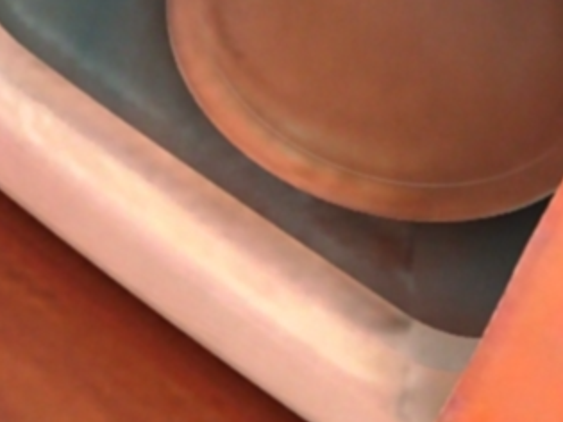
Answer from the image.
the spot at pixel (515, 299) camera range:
17.2cm
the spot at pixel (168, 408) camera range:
25.4cm
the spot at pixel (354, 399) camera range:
23.9cm
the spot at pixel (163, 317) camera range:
26.3cm
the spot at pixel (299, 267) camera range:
23.7cm
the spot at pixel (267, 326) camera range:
24.1cm
